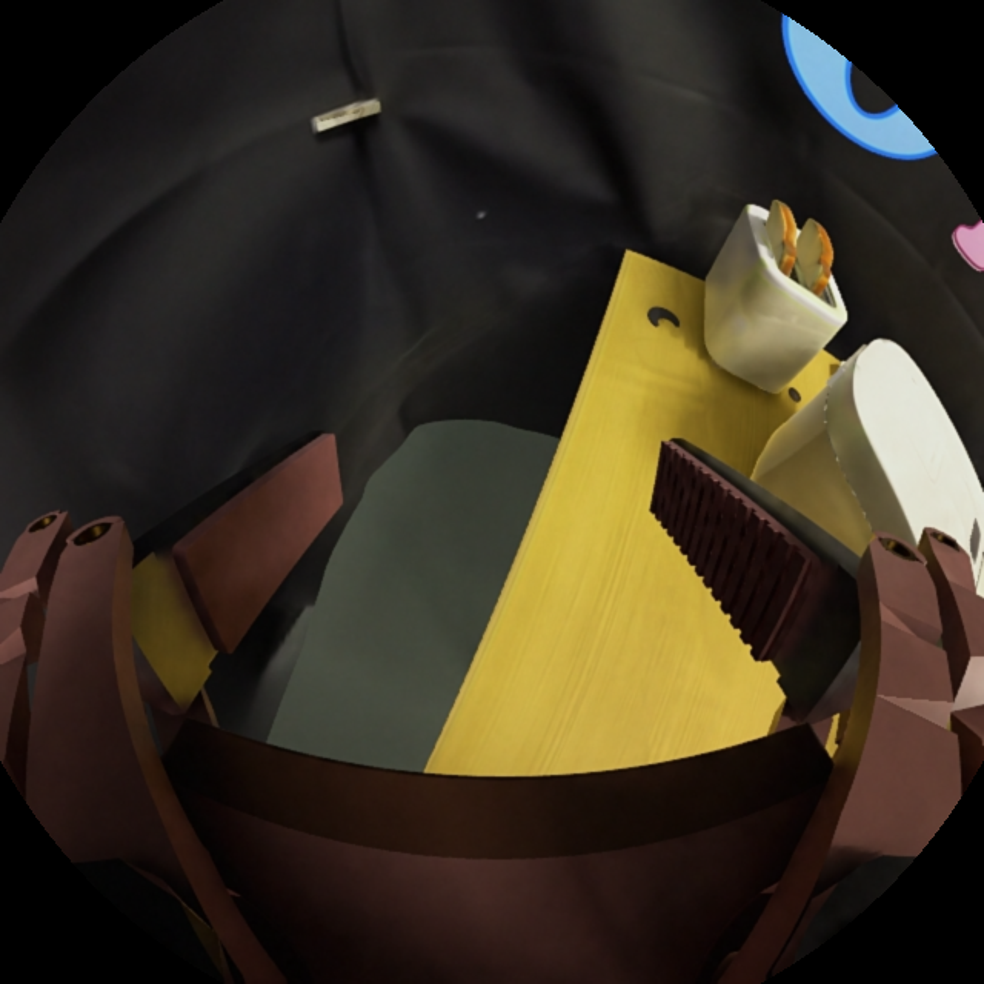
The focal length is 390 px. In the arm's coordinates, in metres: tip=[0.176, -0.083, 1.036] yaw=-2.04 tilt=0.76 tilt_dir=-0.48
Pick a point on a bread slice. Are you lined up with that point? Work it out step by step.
Bread slice: pixel (784, 226)
Where the gripper would land if it went straight down: (484, 611)
Error right in the image ≈ 0.300 m
Error up in the image ≈ 0.308 m
Image right, in the arm's axes = (cos(yaw), sin(yaw)) = (cos(-2.04), sin(-2.04)) = (-0.452, -0.892)
Image up, in the arm's axes = (-sin(yaw), cos(yaw)) = (0.892, -0.452)
Move = error right × image right + error up × image up = 0.300 × (-0.452, -0.892) + 0.308 × (0.892, -0.452) = (0.139, -0.407) m
Target = tip + move = (0.176, -0.083) + (0.139, -0.407) = (0.315, -0.490) m
Distance to move = √(0.139² + (-0.407)²) = 0.430 m
Lined up (within 0.02 m)? 0.430 ≥ 0.02, so no
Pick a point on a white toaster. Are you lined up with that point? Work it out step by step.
White toaster: pixel (763, 334)
Where the gripper would land if it went straight down: (484, 611)
Error right in the image ≈ 0.299 m
Error up in the image ≈ 0.238 m
Image right, in the arm's axes = (cos(yaw), sin(yaw)) = (cos(-2.04), sin(-2.04)) = (-0.452, -0.892)
Image up, in the arm's axes = (-sin(yaw), cos(yaw)) = (0.892, -0.452)
Move = error right × image right + error up × image up = 0.299 × (-0.452, -0.892) + 0.238 × (0.892, -0.452) = (0.077, -0.374) m
Target = tip + move = (0.176, -0.083) + (0.077, -0.374) = (0.253, -0.457) m
Distance to move = √(0.077² + (-0.374)²) = 0.382 m
Lined up (within 0.02 m)? 0.382 ≥ 0.02, so no
